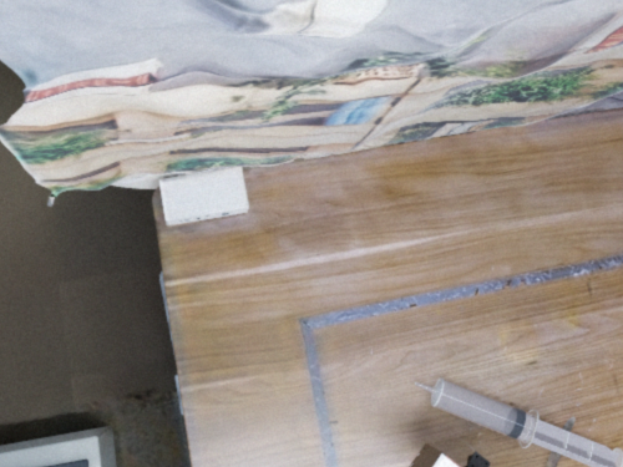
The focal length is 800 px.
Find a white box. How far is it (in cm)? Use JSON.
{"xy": [202, 193], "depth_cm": 131.6}
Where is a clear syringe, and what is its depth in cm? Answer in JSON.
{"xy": [562, 442], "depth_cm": 128.0}
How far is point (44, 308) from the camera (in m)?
2.15
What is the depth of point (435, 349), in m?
1.33
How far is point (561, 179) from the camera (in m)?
1.42
